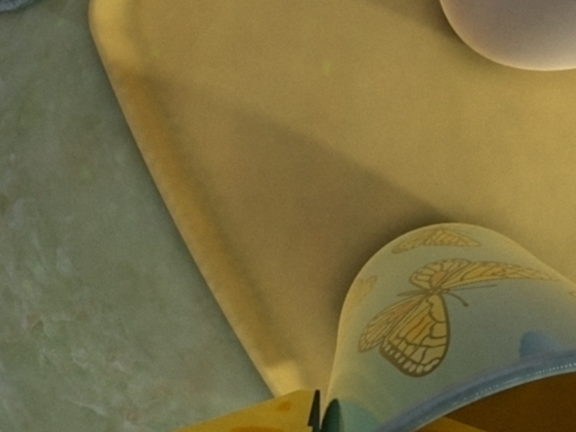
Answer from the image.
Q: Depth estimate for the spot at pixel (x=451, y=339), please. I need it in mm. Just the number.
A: 59
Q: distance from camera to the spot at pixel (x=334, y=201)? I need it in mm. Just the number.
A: 163
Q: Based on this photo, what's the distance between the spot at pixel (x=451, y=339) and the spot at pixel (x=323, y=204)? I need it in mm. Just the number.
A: 108
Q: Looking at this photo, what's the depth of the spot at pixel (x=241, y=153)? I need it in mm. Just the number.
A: 167
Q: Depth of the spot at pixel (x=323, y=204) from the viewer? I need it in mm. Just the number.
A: 164
